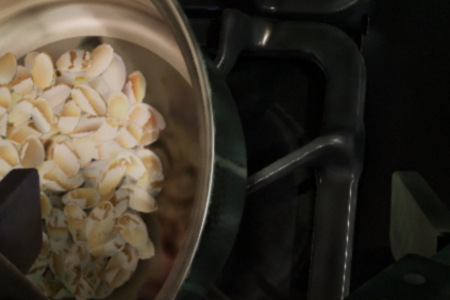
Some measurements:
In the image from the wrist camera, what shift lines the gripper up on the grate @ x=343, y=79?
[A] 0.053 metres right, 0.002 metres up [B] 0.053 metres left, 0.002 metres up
[A] 0.053 metres right, 0.002 metres up
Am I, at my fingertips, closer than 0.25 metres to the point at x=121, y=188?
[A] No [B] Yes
[B] Yes
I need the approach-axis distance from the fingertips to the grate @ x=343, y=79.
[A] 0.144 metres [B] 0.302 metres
[A] 0.144 metres
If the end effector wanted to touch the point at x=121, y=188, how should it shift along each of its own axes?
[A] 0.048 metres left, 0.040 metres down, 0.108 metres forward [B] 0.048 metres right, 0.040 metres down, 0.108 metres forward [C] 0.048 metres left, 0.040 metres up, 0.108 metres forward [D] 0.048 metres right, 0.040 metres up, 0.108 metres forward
[A] 0.048 metres left, 0.040 metres down, 0.108 metres forward
